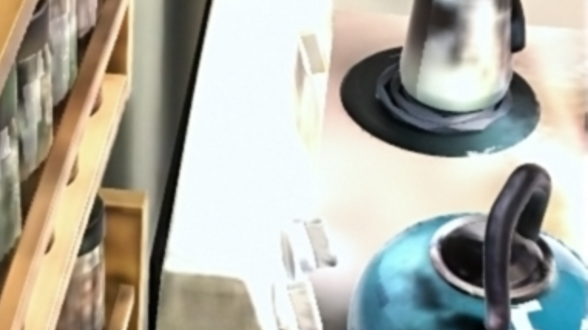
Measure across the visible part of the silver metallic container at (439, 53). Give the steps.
Physical size ≈ 11.0 cm
Edges: (410, 15), (526, 41)
Size in the image = √((526 − 410)² + (41 − 15)²) = 119 px
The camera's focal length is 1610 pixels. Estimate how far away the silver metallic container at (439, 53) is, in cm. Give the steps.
Depth = focal length × physical size / size in the image = 1610 × 11.0 / 119 = 148.8 cm
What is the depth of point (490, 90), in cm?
150.3
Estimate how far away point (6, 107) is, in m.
0.475
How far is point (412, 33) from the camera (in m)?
1.508
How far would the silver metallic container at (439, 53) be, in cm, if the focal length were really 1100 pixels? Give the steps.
Depth = focal length × physical size / size in the image = 1100 × 11.0 / 119 = 101.7 cm
